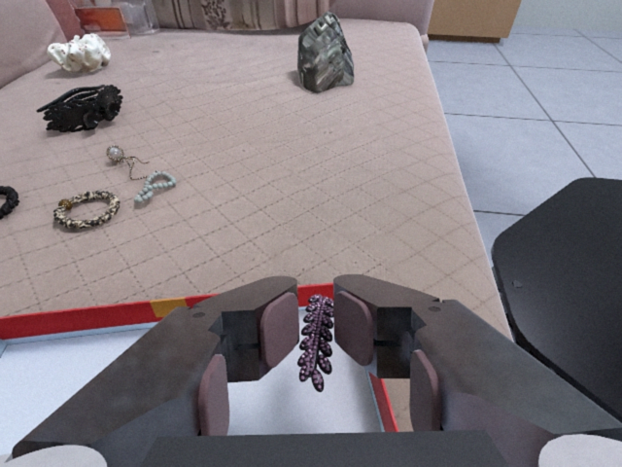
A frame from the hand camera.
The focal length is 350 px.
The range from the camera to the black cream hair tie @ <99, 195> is 15.1 inches.
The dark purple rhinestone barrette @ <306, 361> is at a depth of 6.9 inches.
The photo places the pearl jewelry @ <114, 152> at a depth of 16.8 inches.
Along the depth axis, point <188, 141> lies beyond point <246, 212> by 4.1 inches.
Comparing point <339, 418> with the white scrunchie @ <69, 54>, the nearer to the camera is point <339, 418>.
